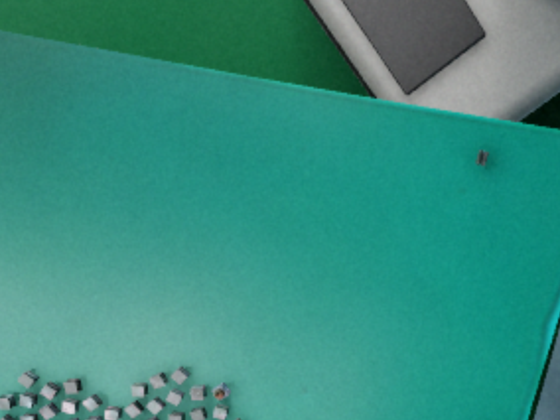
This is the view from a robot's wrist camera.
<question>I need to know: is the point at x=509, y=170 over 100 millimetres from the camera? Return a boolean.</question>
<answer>true</answer>
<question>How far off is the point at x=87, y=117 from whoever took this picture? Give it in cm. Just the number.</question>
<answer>20.5</answer>
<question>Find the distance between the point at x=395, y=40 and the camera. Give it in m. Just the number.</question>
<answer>0.668</answer>
